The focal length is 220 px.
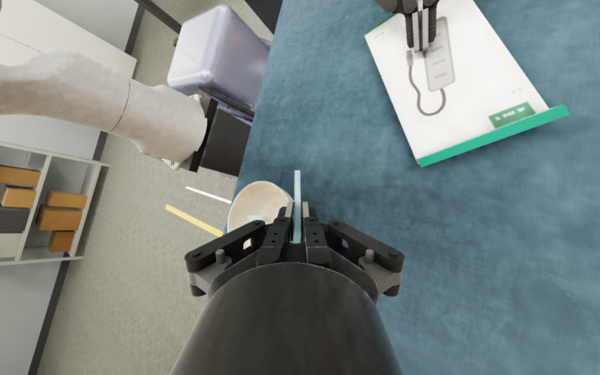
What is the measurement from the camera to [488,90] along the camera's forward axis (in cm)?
20.9

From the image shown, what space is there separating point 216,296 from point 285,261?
0.050 meters

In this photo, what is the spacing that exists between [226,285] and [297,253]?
0.056 metres

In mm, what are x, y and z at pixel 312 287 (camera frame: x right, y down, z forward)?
(4, 31, 67)

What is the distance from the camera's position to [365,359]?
0.052 m

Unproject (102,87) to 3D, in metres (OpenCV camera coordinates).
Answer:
(-0.313, -0.160, 0.344)

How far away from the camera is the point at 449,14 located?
9.44 inches

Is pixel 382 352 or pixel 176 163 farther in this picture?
pixel 176 163

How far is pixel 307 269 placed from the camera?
0.245 feet

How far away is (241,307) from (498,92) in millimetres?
282

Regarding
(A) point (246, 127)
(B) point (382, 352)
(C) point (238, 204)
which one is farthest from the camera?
(A) point (246, 127)

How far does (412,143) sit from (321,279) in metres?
0.220

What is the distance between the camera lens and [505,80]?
0.668 ft

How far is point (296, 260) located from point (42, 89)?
0.432 metres

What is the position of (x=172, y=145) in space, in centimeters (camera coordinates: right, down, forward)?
(-26.8, -8.8, 45.5)

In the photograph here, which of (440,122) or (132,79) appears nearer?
(440,122)

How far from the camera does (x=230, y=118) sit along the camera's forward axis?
0.522m

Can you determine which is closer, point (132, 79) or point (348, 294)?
point (348, 294)

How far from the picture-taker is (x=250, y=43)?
1.891 feet

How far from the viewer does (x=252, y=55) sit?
586mm

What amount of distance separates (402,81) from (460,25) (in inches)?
3.01

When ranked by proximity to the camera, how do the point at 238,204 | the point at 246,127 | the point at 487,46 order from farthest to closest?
the point at 246,127 > the point at 238,204 > the point at 487,46

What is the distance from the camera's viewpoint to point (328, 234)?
15.9 centimetres
